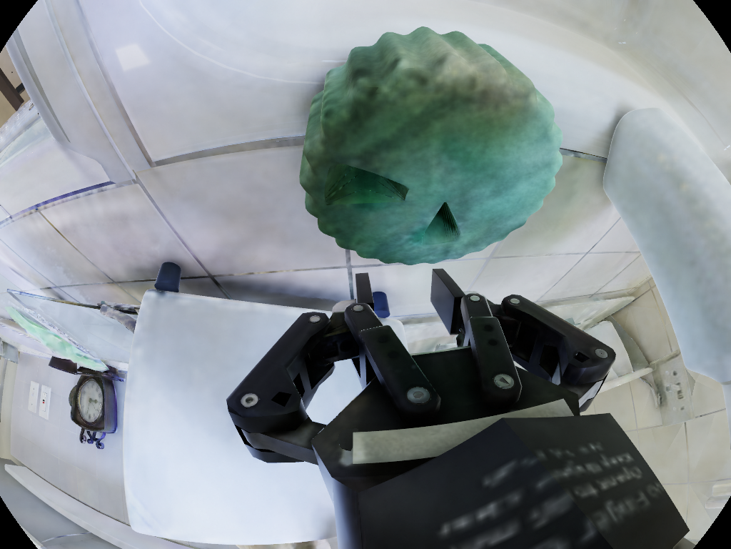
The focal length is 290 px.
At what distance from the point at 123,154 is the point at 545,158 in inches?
7.31

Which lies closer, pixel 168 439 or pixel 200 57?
pixel 200 57

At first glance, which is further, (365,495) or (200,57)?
(200,57)

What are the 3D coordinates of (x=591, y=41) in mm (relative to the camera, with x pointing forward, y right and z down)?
(171, 235, -243)

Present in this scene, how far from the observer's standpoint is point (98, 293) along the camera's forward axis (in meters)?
0.22

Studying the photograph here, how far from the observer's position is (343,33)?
0.339ft

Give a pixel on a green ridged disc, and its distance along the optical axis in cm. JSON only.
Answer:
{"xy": [409, 120], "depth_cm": 7.0}

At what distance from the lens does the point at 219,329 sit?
0.634ft

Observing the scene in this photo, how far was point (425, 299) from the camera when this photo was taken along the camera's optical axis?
281 millimetres

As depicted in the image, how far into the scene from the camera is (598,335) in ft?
1.19

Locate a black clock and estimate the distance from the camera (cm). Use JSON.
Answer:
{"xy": [93, 416], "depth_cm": 47.7}

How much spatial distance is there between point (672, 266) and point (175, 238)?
290 millimetres

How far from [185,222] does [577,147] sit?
0.765 ft

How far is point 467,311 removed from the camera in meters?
0.12

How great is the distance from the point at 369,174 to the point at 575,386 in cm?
10.7

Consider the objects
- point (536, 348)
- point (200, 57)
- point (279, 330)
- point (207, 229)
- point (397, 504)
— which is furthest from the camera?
point (279, 330)

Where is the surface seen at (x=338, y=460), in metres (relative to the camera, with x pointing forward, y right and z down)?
(0.063, -0.007, 0.046)

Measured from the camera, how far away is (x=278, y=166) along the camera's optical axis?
0.429 ft

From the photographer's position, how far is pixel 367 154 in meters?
0.08
